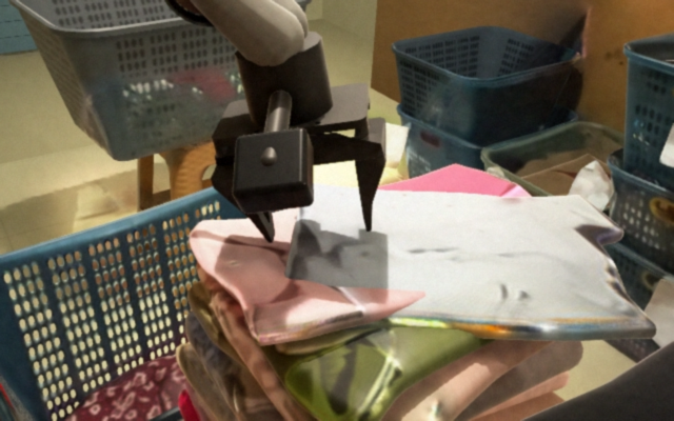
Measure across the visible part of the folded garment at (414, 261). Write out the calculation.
Actual span ≈ 24.6 cm
Endpoints: (288, 256), (618, 270)
Span in pixels = sqrt((618 - 288)^2 + (270 - 256)^2) = 330 px
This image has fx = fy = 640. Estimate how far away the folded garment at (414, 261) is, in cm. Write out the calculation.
Distance from the camera = focal length * actual span / span in pixels = 640 * 24.6 / 330 = 47.7 cm
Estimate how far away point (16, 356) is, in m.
0.99
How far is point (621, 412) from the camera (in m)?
0.26
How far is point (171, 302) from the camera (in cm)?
114.7
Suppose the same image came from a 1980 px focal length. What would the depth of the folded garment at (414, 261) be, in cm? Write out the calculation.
Distance from the camera = focal length * actual span / span in pixels = 1980 * 24.6 / 330 = 147.6 cm
